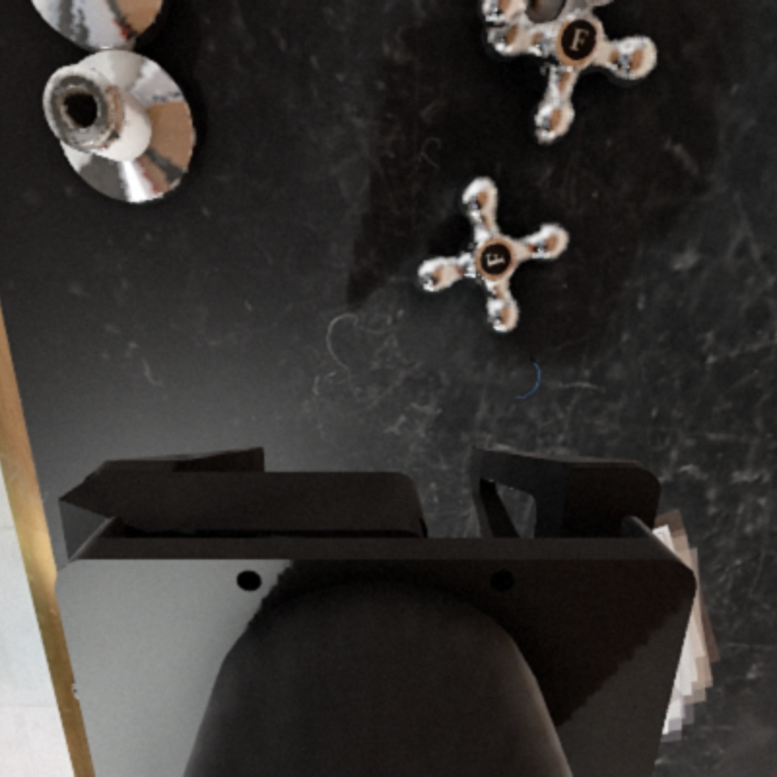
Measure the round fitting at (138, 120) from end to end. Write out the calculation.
True span ≈ 5.7 cm
Opposite edges: (66, 157), (188, 96)
Span in pixels = √((188 − 66)² + (157 − 96)²) = 136 px
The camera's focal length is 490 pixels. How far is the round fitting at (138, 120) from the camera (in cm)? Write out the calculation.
Depth = focal length × true span ÷ span in pixels = 490 × 5.7 ÷ 136 = 20.5 cm
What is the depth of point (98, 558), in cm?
7.6
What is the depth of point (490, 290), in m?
0.208
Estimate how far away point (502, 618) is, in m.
0.079
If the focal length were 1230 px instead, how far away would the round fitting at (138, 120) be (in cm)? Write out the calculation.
Depth = focal length × true span ÷ span in pixels = 1230 × 5.7 ÷ 136 = 51.6 cm
